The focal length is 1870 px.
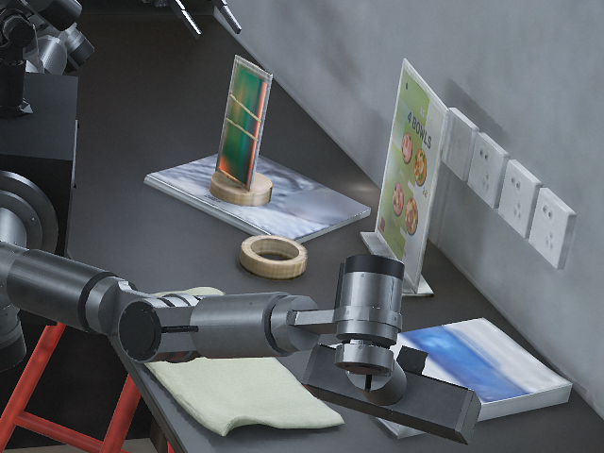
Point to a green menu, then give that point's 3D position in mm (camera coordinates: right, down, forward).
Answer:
[400, 175], at (154, -80, 2912)

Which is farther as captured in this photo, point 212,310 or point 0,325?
point 0,325

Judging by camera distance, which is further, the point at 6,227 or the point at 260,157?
the point at 260,157

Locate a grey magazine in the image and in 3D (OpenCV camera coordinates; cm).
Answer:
(286, 216), at (-2.5, -1.6, 302.6)

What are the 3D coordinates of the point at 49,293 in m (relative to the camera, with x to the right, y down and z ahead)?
(-0.260, 0.070, 1.929)

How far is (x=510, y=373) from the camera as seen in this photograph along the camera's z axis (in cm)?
262.1

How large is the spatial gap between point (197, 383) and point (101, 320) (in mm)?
620

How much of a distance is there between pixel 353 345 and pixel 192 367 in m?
0.94

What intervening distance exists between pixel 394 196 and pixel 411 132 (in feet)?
0.41

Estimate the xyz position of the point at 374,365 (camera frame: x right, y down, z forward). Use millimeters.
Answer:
(62, 120, 1618)

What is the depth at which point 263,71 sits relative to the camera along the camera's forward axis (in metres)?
2.97

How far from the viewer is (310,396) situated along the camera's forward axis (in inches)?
98.48

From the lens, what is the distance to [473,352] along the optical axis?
2.66 m

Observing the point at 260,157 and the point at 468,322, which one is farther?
the point at 260,157

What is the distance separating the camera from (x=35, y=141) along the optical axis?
7.550 ft

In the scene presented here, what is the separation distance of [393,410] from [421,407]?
27mm

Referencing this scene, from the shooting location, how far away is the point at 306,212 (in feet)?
10.02

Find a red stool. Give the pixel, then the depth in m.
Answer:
(24,418), 3.633 m

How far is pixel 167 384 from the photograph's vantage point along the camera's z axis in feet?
8.15

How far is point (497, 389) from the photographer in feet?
8.44
